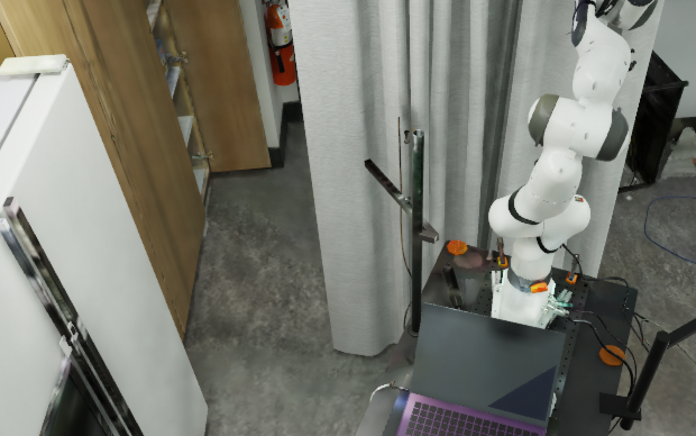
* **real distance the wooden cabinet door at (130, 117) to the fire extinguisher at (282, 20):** 120 centimetres.
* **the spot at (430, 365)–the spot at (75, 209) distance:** 93 centimetres.
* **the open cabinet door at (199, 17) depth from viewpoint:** 315 centimetres.
